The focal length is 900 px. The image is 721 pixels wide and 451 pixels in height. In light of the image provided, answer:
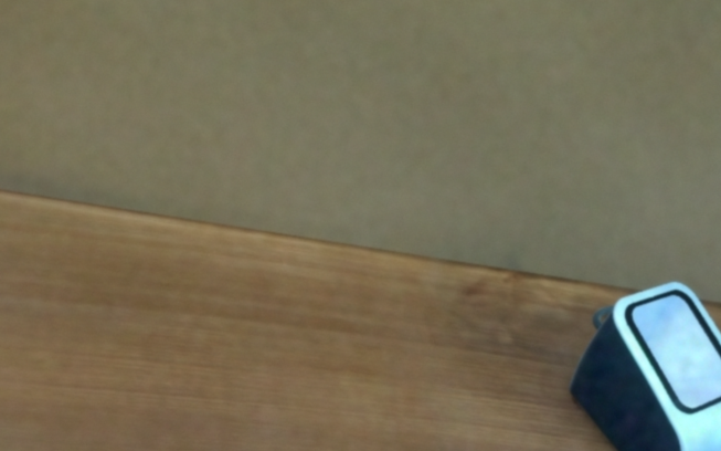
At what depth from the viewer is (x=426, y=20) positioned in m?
0.611

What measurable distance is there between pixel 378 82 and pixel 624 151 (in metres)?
0.204

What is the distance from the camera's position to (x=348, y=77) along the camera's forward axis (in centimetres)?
63.6

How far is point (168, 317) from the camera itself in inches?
24.31

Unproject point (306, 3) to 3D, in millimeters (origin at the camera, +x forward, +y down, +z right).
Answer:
(593, -147, -36)

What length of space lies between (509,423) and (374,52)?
0.273 metres

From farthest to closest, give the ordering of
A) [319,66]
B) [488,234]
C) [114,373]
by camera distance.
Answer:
[488,234], [319,66], [114,373]

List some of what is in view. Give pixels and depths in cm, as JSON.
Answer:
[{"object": "barcode scanner", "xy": [672, 370], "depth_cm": 65.9}]

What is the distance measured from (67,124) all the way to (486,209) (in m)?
0.331

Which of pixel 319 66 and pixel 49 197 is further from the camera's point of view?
pixel 49 197

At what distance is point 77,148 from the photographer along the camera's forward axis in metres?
0.652

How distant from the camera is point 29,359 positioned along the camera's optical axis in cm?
55.5

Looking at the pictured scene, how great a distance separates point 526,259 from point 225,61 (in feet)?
1.031

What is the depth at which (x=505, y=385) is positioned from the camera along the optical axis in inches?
26.23

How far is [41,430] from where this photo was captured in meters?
0.520

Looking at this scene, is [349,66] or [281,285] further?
[281,285]

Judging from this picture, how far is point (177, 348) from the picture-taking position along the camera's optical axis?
0.599 m

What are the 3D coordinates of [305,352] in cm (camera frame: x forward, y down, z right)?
(63.2, 8.8, -3.9)
